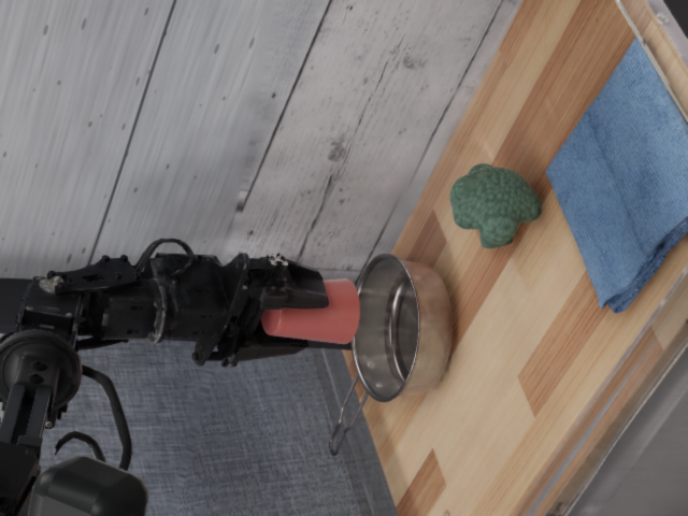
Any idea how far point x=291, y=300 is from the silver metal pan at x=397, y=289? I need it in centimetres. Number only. 11.3
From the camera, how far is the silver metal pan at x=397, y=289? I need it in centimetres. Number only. 104.8
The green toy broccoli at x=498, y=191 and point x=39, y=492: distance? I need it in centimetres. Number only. 50.3
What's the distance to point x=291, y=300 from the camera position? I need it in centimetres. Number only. 95.7
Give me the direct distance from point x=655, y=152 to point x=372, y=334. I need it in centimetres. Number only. 31.6
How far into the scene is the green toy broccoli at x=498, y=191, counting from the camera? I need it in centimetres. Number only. 88.3
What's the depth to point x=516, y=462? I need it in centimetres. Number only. 90.9
